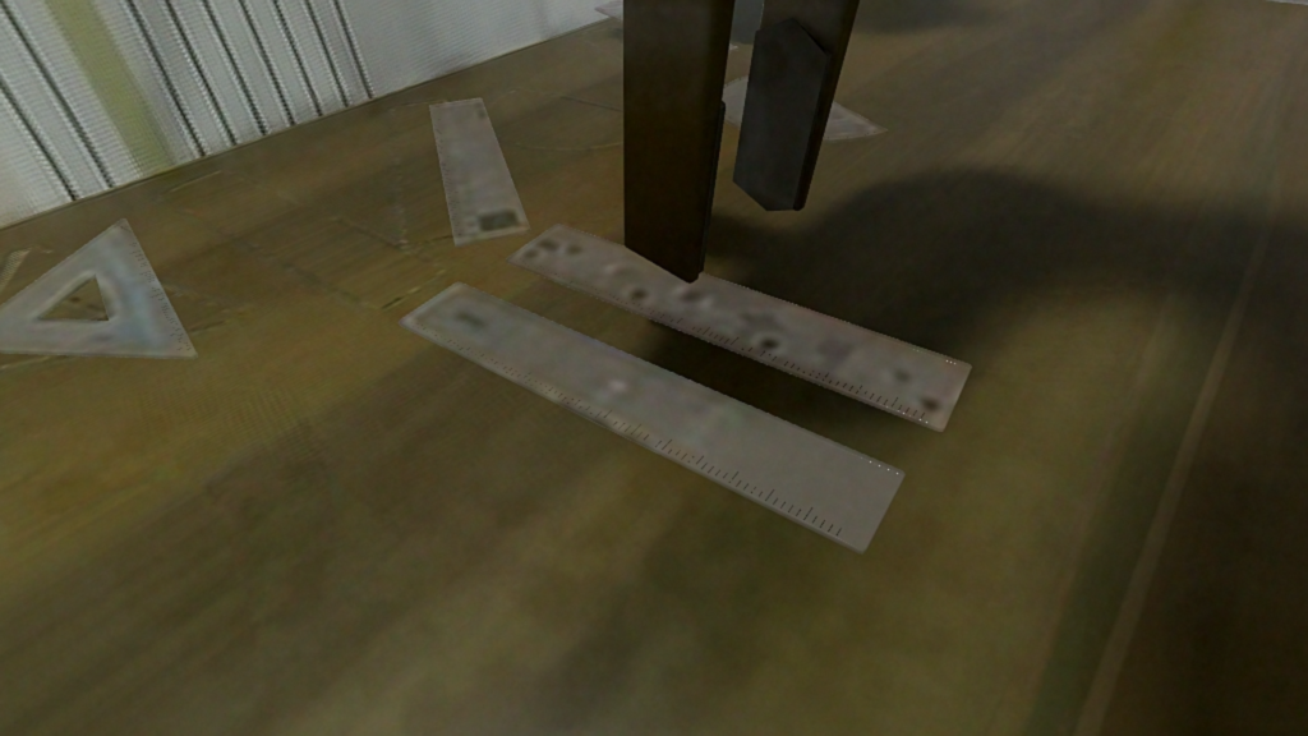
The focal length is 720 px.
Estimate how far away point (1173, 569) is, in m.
0.154
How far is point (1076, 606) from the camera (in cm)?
14.9
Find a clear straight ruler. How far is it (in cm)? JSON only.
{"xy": [468, 128], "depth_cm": 36.0}
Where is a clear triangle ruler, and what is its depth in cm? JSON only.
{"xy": [132, 295], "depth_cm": 25.1}
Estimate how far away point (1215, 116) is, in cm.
34.0
